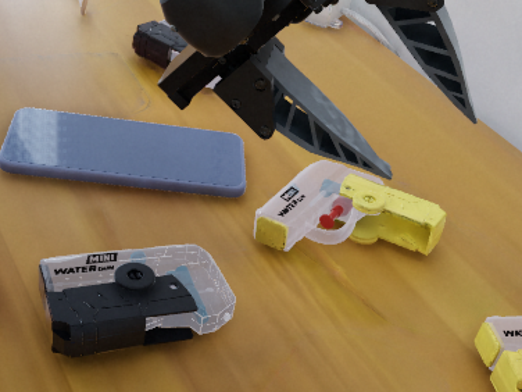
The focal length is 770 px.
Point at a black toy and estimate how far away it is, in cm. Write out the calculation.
Position in the image: (95, 316)
Endpoints: (46, 326), (195, 303)
Size in the image = sqrt((195 - 46)**2 + (326 - 303)**2) = 151 px
True size ~ 7.3 cm
Depth = focal length * true size / size in the image = 770 * 7.3 / 151 = 37.2 cm
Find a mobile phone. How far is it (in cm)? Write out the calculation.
Position in the image: (113, 161)
Endpoints: (5, 138), (244, 165)
Size in the image = sqrt((244 - 5)**2 + (165 - 138)**2) = 241 px
True size ~ 15.8 cm
Depth = focal length * true size / size in the image = 770 * 15.8 / 241 = 50.5 cm
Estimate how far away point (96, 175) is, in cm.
49.3
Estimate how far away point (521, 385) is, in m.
0.392
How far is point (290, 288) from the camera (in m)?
0.453
